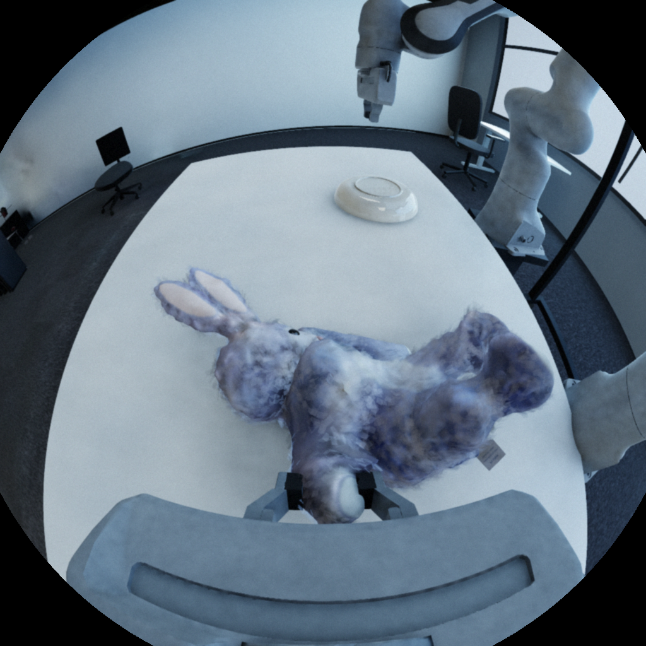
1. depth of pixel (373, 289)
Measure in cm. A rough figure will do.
Roughly 34 cm
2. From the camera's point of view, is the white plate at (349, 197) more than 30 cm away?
Yes
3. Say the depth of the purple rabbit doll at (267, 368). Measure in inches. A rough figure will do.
Roughly 7 in
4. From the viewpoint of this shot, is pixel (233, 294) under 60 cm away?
Yes
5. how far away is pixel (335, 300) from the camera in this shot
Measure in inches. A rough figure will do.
Roughly 13 in
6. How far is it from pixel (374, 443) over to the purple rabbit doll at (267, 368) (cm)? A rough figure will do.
Roughly 9 cm
